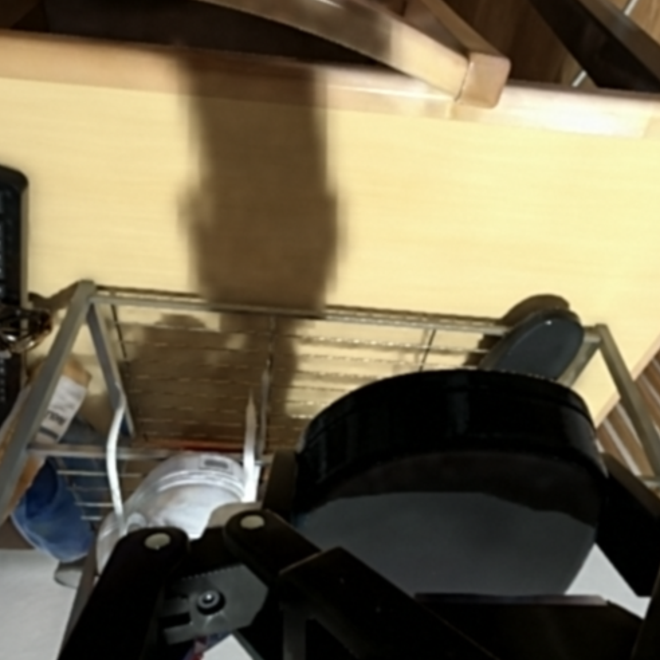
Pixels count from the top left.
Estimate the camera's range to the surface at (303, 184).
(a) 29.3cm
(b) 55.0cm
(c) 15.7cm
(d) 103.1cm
b
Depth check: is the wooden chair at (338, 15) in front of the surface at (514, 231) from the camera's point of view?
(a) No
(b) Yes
b
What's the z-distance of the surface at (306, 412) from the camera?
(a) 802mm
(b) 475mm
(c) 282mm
a
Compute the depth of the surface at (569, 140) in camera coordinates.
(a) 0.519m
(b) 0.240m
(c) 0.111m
a
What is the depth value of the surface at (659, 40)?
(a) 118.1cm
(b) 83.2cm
a
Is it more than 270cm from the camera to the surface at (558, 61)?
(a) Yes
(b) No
b
